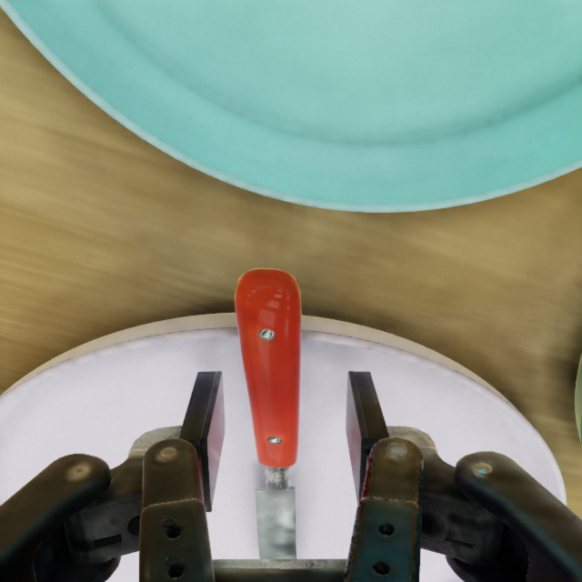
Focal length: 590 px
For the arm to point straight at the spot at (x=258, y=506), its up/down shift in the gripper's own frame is seven centimetres down.
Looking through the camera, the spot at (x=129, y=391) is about twenty-one centimetres away.
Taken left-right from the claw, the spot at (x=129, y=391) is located six centimetres to the left.
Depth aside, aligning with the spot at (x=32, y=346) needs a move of nine centimetres to the left and one centimetre up.
